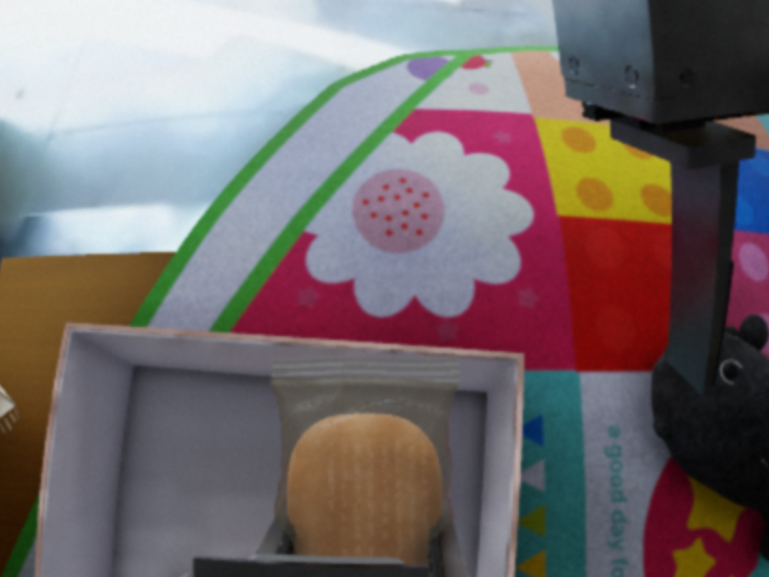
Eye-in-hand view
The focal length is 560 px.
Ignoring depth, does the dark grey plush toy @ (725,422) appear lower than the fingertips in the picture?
no
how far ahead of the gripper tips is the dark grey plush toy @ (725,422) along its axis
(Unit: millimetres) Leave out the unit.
48
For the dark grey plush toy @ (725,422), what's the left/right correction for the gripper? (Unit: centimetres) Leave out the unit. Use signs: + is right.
15.3
